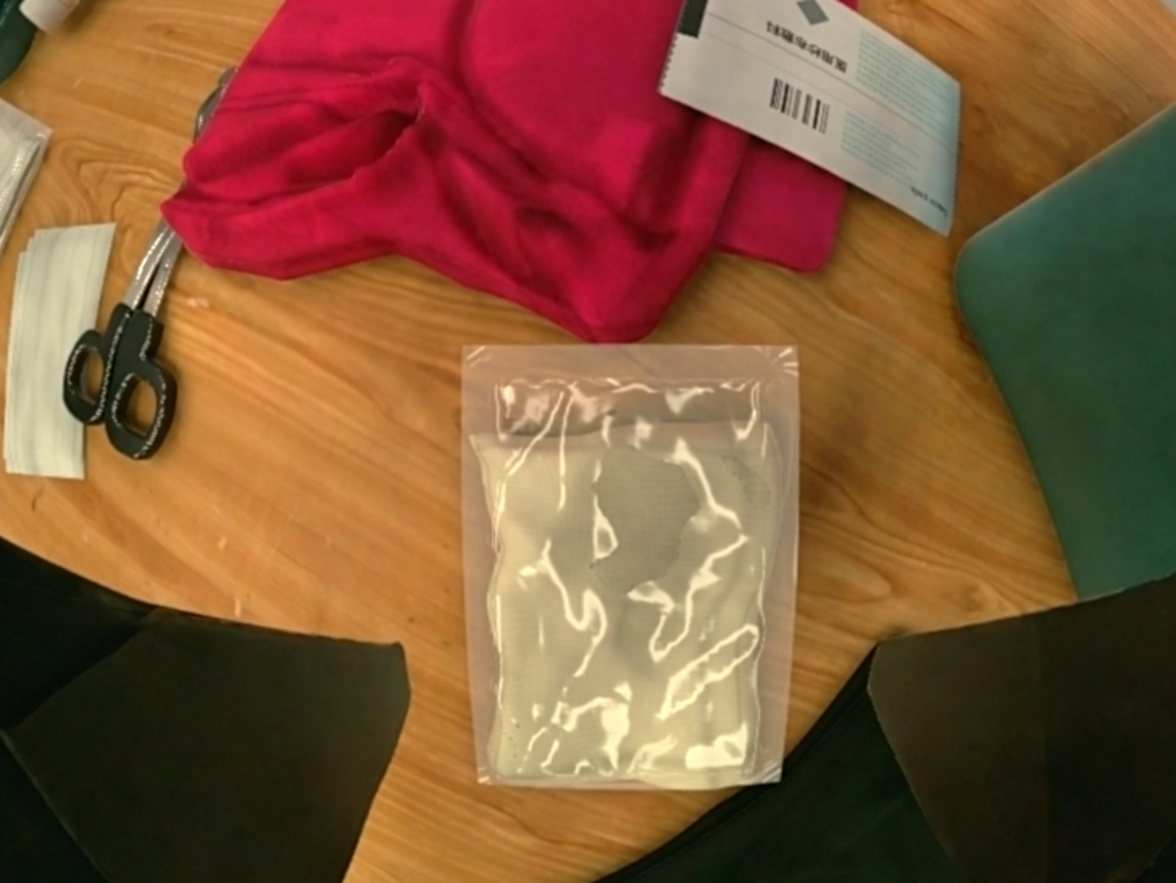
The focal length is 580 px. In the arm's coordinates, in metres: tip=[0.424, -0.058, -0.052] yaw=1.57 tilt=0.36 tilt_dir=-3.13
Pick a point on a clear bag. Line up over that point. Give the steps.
Clear bag: pixel (668, 612)
Where the gripper would land: (636, 575)
Error right in the picture ≈ 0.008 m
Error up in the picture ≈ -0.010 m
Picture right, in the arm's axes = (cos(yaw), sin(yaw)) = (cos(1.57), sin(1.57)) = (0.001, 1.000)
Picture up, in the arm's axes = (-sin(yaw), cos(yaw)) = (-1.000, 0.001)
Move = error right × picture right + error up × picture up = 0.008 × (0.001, 1.000) + (-0.010) × (-1.000, 0.001) = (0.010, 0.008) m
Goal = tip + move = (0.424, -0.058) + (0.010, 0.008) = (0.434, -0.050) m
Length of the move = √(0.010² + 0.008²) = 0.013 m
Lined up before moving (within 0.02 m)? 0.013 < 0.02, so yes
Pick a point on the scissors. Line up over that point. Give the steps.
Scissors: pixel (126, 325)
Where the gripper would land: (636, 575)
Error right in the picture ≈ -0.170 m
Error up in the picture ≈ 0.066 m
Picture right, in the arm's axes = (cos(yaw), sin(yaw)) = (cos(1.57), sin(1.57)) = (0.001, 1.000)
Picture up, in the arm's axes = (-sin(yaw), cos(yaw)) = (-1.000, 0.001)
Move = error right × picture right + error up × picture up = -0.170 × (0.001, 1.000) + 0.066 × (-1.000, 0.001) = (-0.066, -0.170) m
Goal = tip + move = (0.424, -0.058) + (-0.066, -0.170) = (0.358, -0.228) m
Length of the move = √((-0.066)² + (-0.170)²) = 0.182 m
Lined up before moving (within 0.02 m)? 0.182 ≥ 0.02, so no
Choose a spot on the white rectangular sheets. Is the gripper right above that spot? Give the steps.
White rectangular sheets: pixel (37, 313)
Where the gripper would land: (636, 575)
Error right in the picture ≈ -0.235 m
Error up in the picture ≈ 0.075 m
Picture right, in the arm's axes = (cos(yaw), sin(yaw)) = (cos(1.57), sin(1.57)) = (0.001, 1.000)
Picture up, in the arm's axes = (-sin(yaw), cos(yaw)) = (-1.000, 0.001)
Move = error right × picture right + error up × picture up = -0.235 × (0.001, 1.000) + 0.075 × (-1.000, 0.001) = (-0.075, -0.235) m
Goal = tip + move = (0.424, -0.058) + (-0.075, -0.235) = (0.349, -0.293) m
Length of the move = √((-0.075)² + (-0.235)²) = 0.247 m
Lined up (within 0.02 m)? 0.247 ≥ 0.02, so no
